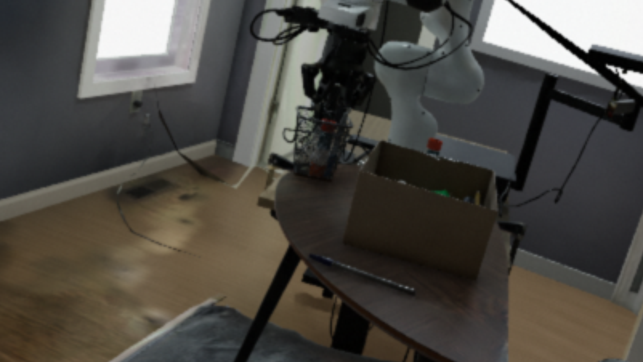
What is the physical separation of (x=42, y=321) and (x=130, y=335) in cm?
27.3

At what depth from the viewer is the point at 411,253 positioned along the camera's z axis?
1060 millimetres

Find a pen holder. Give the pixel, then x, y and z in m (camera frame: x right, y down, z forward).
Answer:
(299, 170), at (-0.038, -0.019, 1.328)

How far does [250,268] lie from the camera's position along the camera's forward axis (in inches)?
123.45

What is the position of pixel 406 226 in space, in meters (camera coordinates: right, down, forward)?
(0.120, 0.064, 1.052)

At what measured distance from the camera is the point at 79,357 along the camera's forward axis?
7.625 ft

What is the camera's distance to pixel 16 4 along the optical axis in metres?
2.814

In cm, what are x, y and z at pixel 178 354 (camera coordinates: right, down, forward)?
(-29.4, 36.1, 160.7)

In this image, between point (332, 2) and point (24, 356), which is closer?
point (332, 2)

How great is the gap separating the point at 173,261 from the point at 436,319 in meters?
2.254

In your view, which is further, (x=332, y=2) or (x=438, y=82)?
(x=438, y=82)

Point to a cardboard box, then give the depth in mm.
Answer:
[427, 221], 1044 mm

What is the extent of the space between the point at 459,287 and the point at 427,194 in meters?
0.134

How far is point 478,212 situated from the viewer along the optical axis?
1025 mm

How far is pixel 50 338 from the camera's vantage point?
238.5 cm

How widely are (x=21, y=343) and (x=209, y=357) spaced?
3.229 feet

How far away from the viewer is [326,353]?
1751 millimetres

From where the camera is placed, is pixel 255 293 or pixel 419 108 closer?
pixel 419 108

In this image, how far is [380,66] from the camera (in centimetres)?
170.1
